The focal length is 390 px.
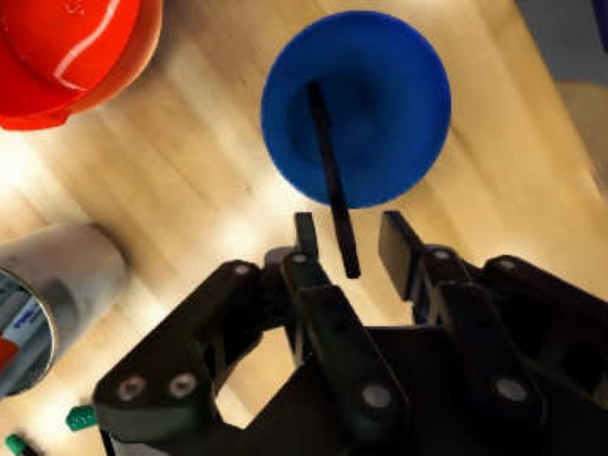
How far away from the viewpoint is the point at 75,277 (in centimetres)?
20.9

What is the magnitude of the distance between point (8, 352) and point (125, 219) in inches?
4.26

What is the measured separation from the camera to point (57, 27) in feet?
0.761

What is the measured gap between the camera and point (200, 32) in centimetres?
24.2

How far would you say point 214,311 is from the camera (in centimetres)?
9.8

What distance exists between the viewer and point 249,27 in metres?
0.243

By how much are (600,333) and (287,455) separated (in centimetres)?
8.4

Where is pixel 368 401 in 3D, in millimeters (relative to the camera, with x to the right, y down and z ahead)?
(11, 31, 69)

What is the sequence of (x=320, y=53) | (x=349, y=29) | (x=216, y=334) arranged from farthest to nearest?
1. (x=320, y=53)
2. (x=349, y=29)
3. (x=216, y=334)

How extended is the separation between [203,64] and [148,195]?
0.096 meters

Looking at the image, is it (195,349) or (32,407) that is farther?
(32,407)

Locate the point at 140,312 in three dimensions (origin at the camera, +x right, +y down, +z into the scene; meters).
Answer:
(-0.123, 0.064, 0.285)

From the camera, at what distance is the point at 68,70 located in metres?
0.239

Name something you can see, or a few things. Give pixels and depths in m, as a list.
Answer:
- black pen [322,127]: 0.206 m

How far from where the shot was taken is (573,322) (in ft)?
0.343

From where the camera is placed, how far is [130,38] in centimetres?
16.7

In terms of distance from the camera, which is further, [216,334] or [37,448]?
[37,448]

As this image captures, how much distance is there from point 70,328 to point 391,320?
0.213 m
